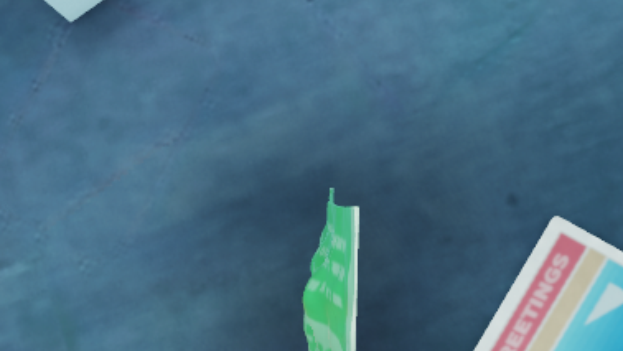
which of the surface at (513, 304) and the green packet at (337, 241) does the camera see from farther away
the surface at (513, 304)
Compute the depth difference, the surface at (551, 289) minus the surface at (330, 256). I need it in centimetres. Roughly is fine.
25 cm
The postcard at (584, 340) — depth in centimetres? Roughly is fine.
41 cm
Please tell me the depth of the surface at (549, 284) as seen from the camera. I need it in centimetres. Roughly is fine.
42 cm
What distance is there between the green packet at (337, 241) and the postcard at (584, 340) in centimetres? Roughly is fine.
30 cm
